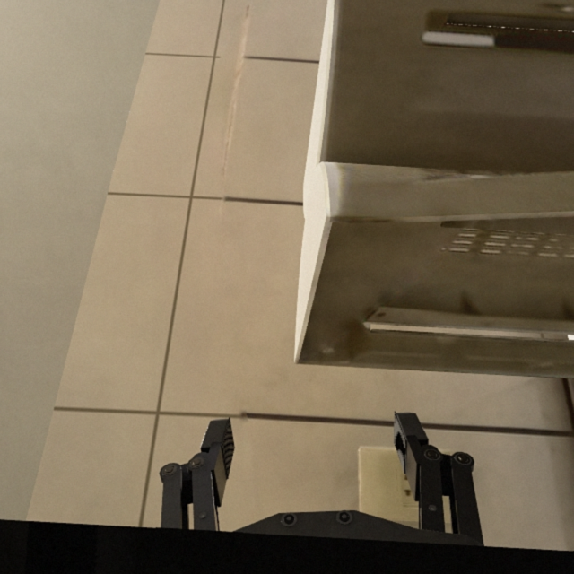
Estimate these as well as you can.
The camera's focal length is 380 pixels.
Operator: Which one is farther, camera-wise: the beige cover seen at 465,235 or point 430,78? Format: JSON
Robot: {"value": "beige cover seen at 465,235"}
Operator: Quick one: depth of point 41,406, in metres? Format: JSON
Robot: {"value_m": 0.48}
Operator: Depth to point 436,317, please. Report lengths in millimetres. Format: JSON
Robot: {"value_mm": 285}
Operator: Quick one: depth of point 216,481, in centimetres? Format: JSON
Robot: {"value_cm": 14}
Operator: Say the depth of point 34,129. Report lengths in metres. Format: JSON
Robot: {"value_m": 0.64}
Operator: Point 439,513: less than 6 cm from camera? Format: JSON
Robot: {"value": false}
